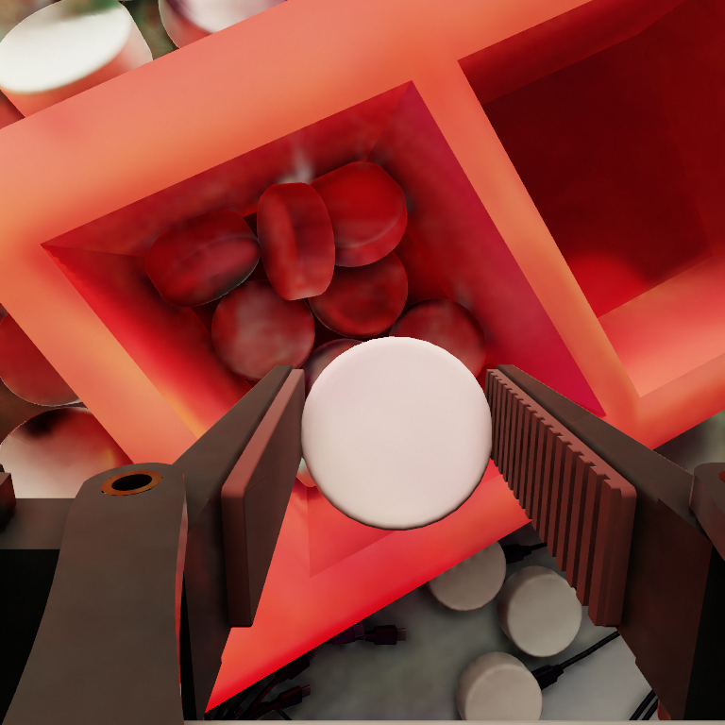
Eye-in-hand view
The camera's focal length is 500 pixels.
I want to know how far the point at x=97, y=149 is from the camera. Report lengths in centimetres. Just the number.
=> 14.6
I want to know how far the disc @ x=224, y=257 is from the camera. Report lengths in centimetres. Just the number.
=> 21.4
I want to know how far the point at x=605, y=314 is from the camera. Report lengths in centimetres. Just the number.
=> 27.2
I want to know how far the point at x=560, y=536 is from the camera. Report lengths in centimetres. Just the number.
=> 8.2
I want to know how far the point at x=5, y=511 is from the camera. Report lengths in centimetres. Just the number.
=> 5.4
I want to know how far the point at x=386, y=631 is from the camera. Report lengths in centimetres. Just the number.
=> 29.2
